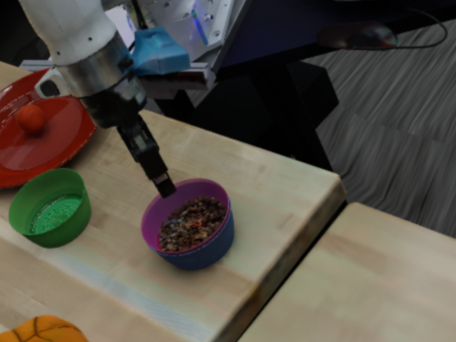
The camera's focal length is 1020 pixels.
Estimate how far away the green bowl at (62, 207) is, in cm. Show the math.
Real size ≈ 11.6 cm
Edge pixels: (25, 236), (83, 178)
Size in the image = √((83 − 25)² + (236 − 178)²) = 82 px
Depth = focal length × real size / size in the image = 1020 × 11.6 / 82 = 144.3 cm
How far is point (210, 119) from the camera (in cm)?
239.8
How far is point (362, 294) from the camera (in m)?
1.154
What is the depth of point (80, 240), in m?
1.410
